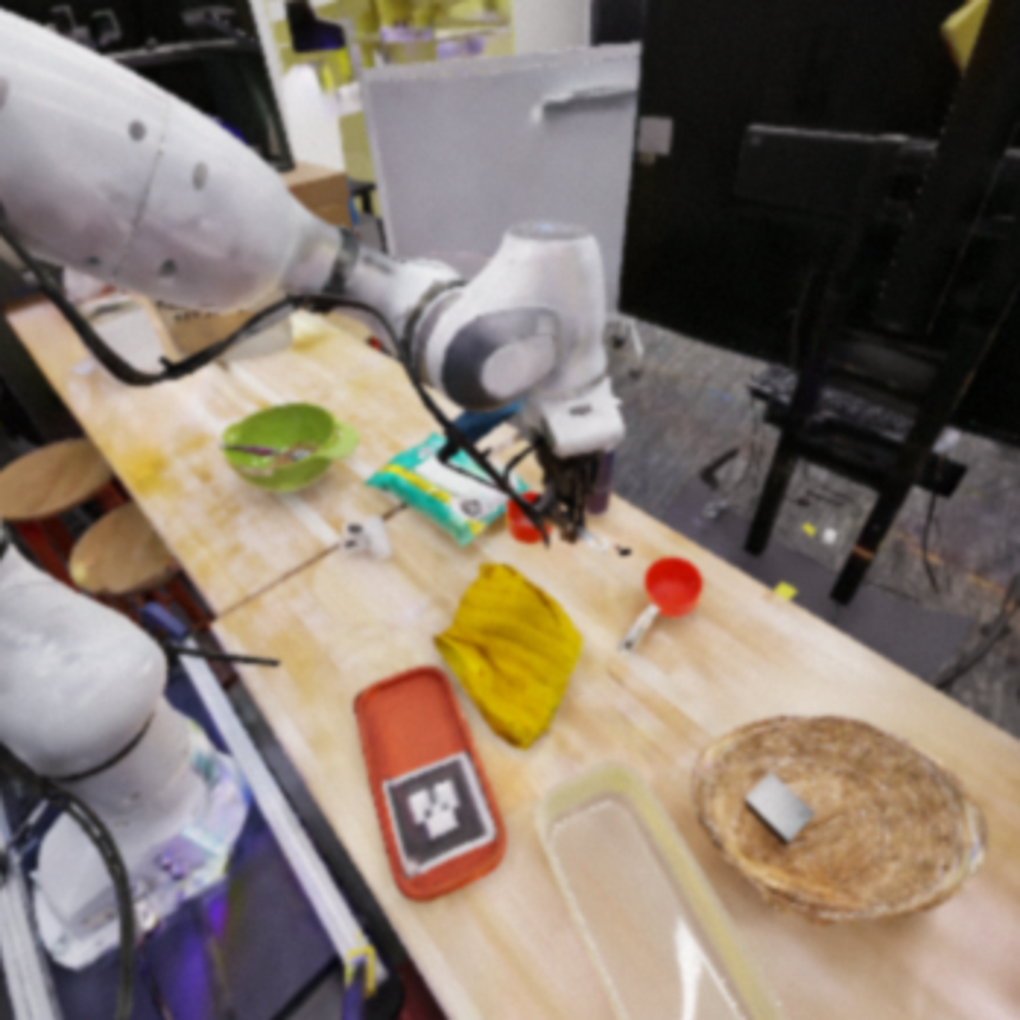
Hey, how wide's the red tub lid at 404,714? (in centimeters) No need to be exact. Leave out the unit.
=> 12
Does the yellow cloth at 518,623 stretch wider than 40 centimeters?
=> no
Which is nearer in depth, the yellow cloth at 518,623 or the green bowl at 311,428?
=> yellow cloth
